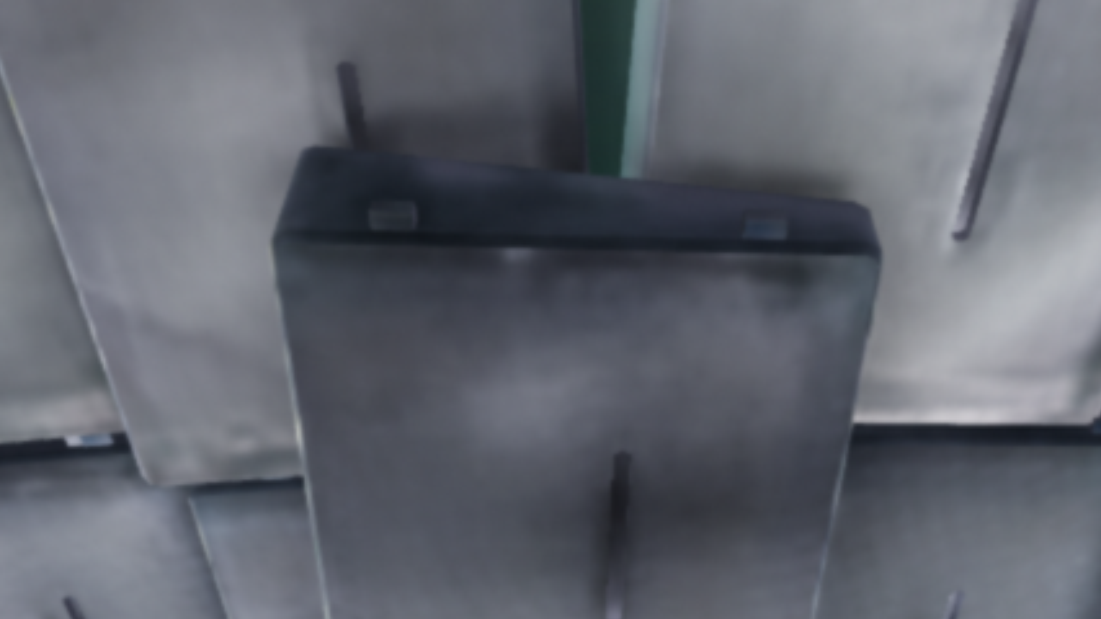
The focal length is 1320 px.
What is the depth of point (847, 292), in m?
0.122
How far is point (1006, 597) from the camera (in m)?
0.166
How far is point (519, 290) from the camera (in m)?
0.121
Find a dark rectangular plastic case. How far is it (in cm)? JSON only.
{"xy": [498, 509], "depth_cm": 13.9}
